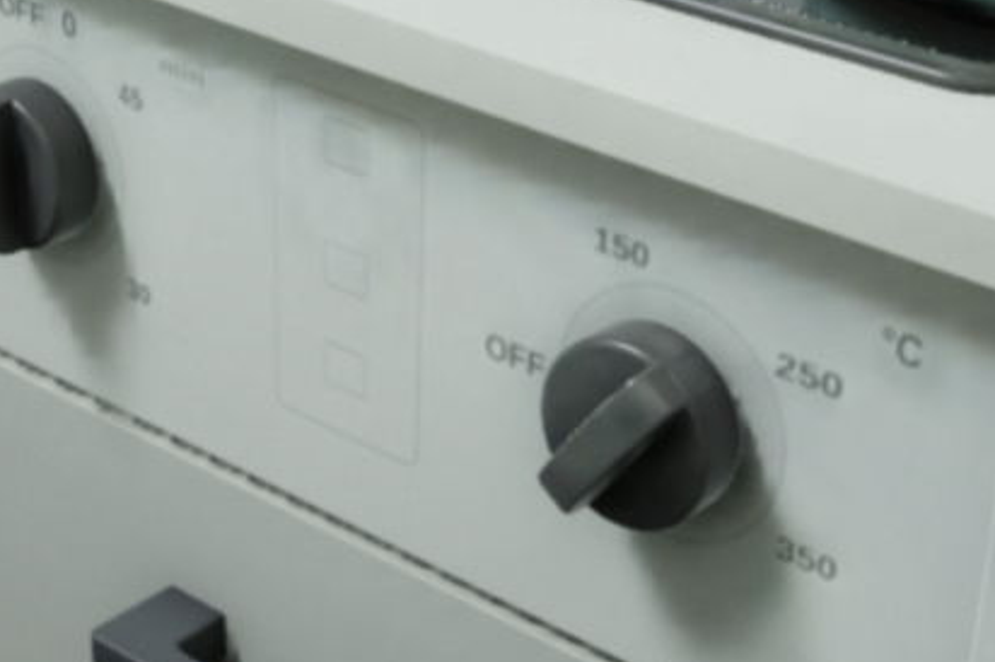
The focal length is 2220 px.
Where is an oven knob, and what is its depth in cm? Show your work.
Location: (619, 431)
Opposite edges: (637, 530), (644, 319)
Size in pixels = sqrt((644 - 637)**2 + (530 - 319)**2) = 211 px
Physical size ~ 4.0 cm
Distance = focal length * physical size / size in pixels = 2220 * 4.0 / 211 = 42.1 cm
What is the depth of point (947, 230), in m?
0.353
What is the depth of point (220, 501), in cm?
51.9
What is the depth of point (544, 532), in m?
0.454
